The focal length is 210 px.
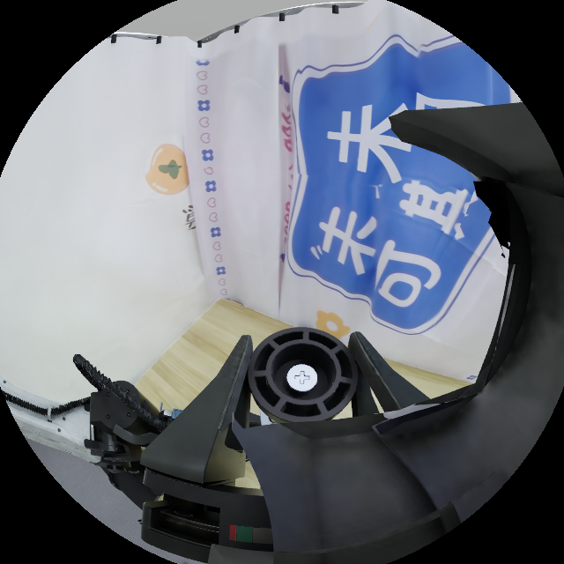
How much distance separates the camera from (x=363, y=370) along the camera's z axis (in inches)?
3.37

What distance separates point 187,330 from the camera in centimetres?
59.5

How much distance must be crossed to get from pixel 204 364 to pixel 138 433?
0.388m

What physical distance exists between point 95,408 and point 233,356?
0.194 meters

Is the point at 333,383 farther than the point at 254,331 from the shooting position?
No

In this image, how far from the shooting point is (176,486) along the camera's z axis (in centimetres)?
3.0

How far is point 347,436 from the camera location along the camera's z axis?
1.8 centimetres

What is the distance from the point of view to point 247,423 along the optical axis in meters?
0.087

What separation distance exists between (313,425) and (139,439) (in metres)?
0.217

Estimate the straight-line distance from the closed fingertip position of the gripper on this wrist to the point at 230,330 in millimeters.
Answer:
537

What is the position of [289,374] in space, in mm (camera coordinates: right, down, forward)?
(4, 50, 103)

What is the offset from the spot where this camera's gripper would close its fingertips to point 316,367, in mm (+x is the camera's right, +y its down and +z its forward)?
(10, 18, 3)

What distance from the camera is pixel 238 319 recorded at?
0.642 metres

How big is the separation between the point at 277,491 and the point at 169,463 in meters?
0.050

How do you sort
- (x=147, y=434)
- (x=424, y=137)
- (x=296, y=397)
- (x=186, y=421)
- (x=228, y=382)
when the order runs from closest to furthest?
(x=424, y=137)
(x=186, y=421)
(x=228, y=382)
(x=296, y=397)
(x=147, y=434)

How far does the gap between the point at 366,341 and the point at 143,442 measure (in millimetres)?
215

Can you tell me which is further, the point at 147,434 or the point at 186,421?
the point at 147,434

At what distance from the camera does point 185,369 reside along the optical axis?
1.602ft

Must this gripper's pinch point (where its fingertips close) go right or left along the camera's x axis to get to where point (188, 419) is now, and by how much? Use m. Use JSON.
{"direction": "left", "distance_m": 0.041}

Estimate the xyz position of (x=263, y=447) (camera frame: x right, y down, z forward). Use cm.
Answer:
(-0.2, 1.4, 1.4)

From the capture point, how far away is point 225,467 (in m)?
0.049

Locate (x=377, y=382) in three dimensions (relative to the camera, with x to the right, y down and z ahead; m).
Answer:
(0.039, 0.040, 0.071)

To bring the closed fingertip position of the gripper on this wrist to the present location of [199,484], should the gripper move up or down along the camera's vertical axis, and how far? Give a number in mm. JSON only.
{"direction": "down", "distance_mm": 59}

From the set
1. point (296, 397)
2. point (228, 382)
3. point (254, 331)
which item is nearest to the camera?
point (228, 382)

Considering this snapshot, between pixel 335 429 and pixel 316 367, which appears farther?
pixel 316 367

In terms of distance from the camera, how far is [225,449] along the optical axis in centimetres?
5.2
